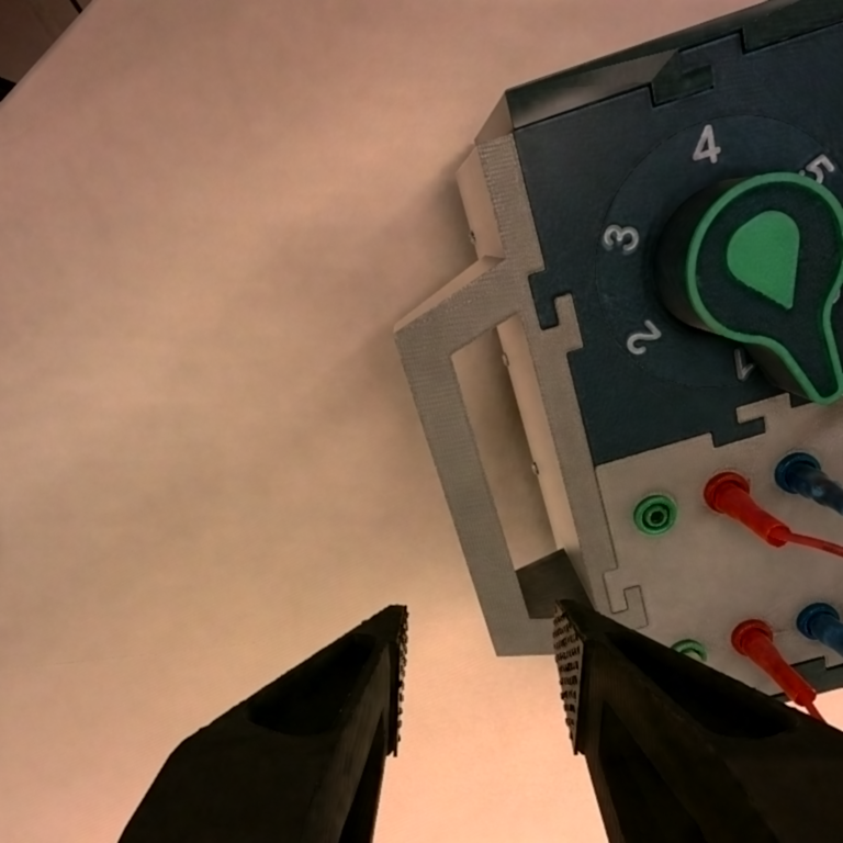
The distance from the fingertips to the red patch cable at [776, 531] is 9.0 centimetres.
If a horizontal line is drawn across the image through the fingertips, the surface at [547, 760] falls below it.
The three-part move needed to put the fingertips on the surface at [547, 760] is 4.8 centimetres right, 18.8 centimetres down and 14.5 centimetres forward.
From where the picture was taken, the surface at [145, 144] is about 23.4 centimetres away.
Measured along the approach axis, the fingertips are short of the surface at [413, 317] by 6.8 centimetres.
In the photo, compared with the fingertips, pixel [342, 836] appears lower.
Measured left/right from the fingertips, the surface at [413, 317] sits 1.9 centimetres left.
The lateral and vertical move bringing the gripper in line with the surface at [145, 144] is 12.6 centimetres left and 11.4 centimetres up.
